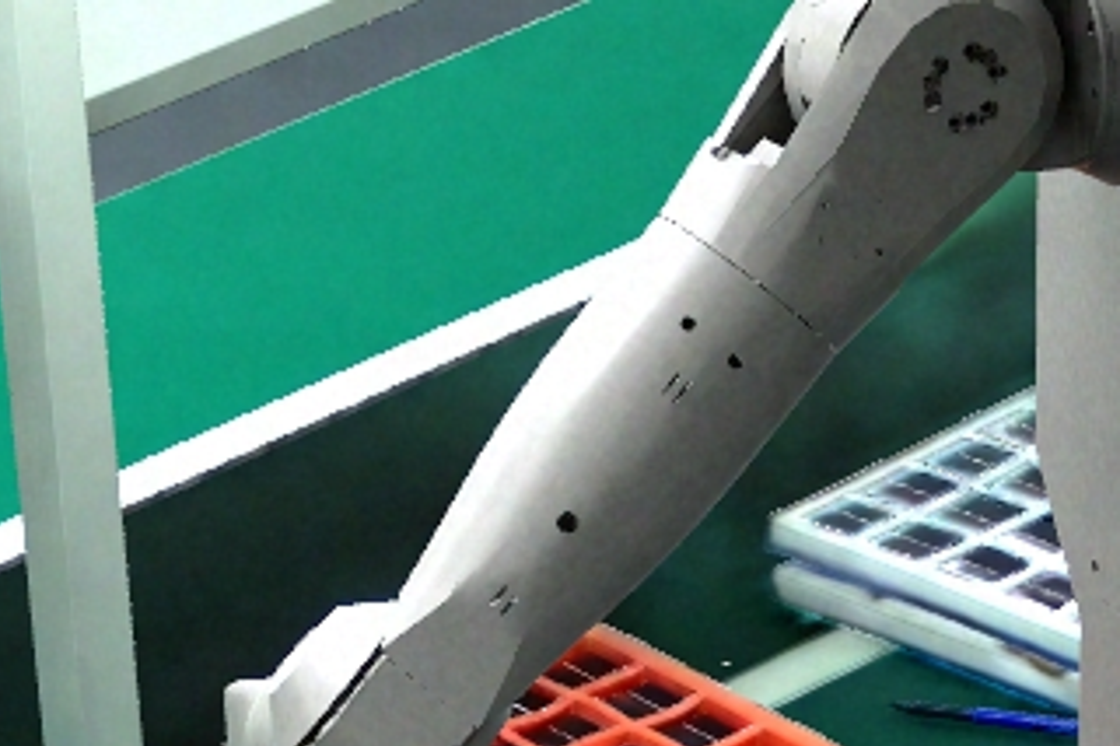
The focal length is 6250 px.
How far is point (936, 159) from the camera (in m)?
3.100
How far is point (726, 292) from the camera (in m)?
3.103
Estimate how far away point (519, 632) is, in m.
3.135
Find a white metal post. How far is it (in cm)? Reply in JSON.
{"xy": [82, 450], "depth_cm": 369.7}
